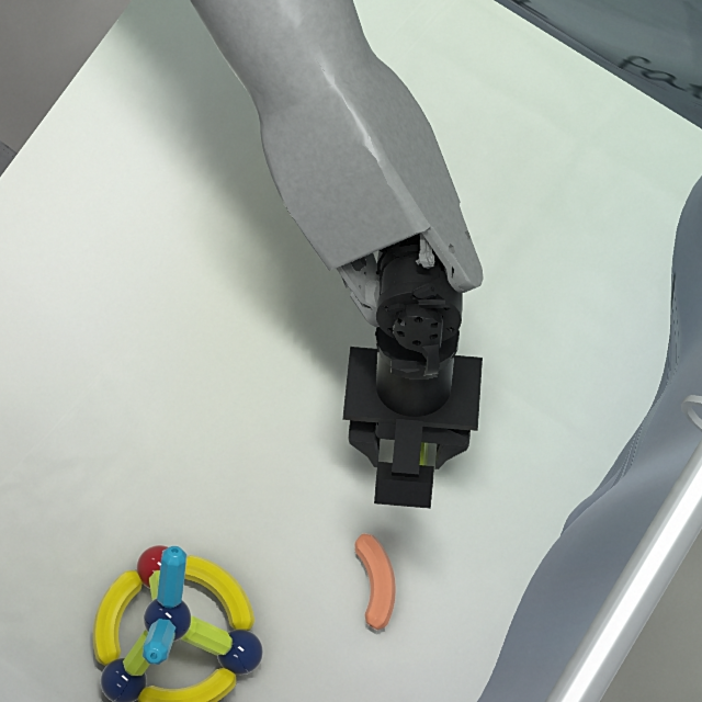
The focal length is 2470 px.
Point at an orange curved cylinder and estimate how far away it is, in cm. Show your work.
Pixel: (366, 543)
Edges: (370, 534), (384, 627)
Size in pixels = √((384 - 370)² + (627 - 534)²) = 94 px
Real size ≈ 7.3 cm
Distance = focal length · real size / size in pixels = 2470 · 7.3 / 94 = 191.8 cm
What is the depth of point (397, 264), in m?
1.766
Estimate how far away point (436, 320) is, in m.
1.752
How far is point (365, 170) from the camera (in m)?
1.712
